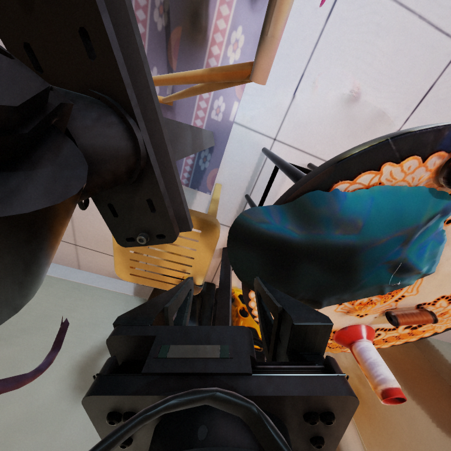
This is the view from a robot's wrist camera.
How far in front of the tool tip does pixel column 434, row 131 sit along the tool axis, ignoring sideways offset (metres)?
Around 0.041 m to go.
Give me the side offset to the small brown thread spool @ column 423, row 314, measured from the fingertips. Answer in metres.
Approximately 0.319 m right.
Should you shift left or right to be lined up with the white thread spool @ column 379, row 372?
Hmm, right.
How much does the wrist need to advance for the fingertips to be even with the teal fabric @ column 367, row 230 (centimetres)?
4.9 cm along the approach axis.
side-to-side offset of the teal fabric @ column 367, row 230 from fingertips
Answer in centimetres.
Roughly 17.6 cm right.
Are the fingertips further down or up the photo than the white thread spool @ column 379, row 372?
The fingertips are further up in the photo.
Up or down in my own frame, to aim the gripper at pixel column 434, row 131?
You'd move up.
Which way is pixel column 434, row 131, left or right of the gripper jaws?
The answer is right.
